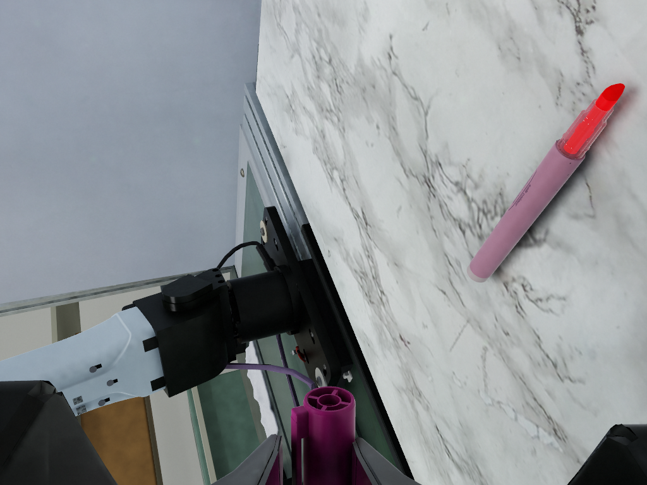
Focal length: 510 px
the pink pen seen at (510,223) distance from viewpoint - 19.7 centimetres.
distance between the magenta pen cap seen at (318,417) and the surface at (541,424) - 14.6 centimetres.
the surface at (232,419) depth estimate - 168.0 centimetres.
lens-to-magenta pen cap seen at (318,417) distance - 11.5 centimetres.
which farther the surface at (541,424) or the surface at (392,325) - The surface at (392,325).
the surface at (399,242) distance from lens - 31.3 centimetres.
